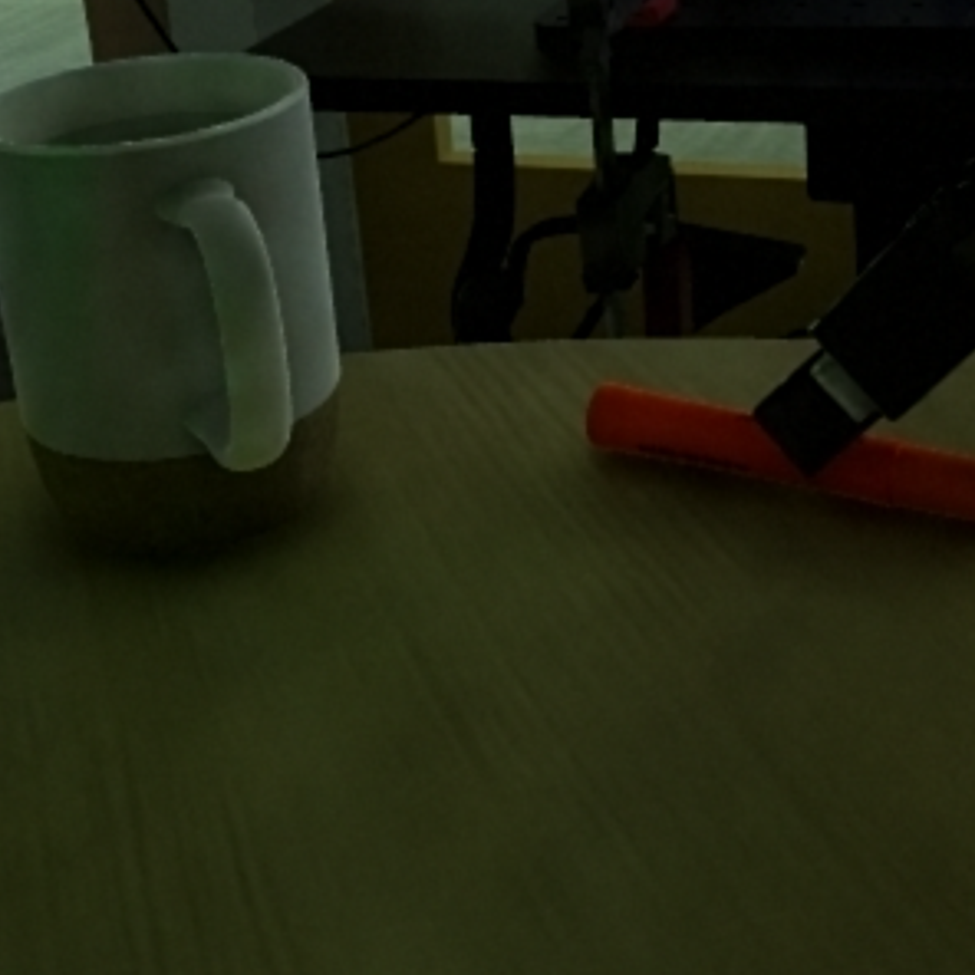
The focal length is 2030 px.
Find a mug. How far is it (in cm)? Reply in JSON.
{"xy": [146, 298], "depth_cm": 49.7}
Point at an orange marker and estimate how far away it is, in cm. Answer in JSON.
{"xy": [620, 406], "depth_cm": 55.2}
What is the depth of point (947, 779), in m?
0.41
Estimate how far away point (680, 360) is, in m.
0.62
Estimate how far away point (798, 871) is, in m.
0.39
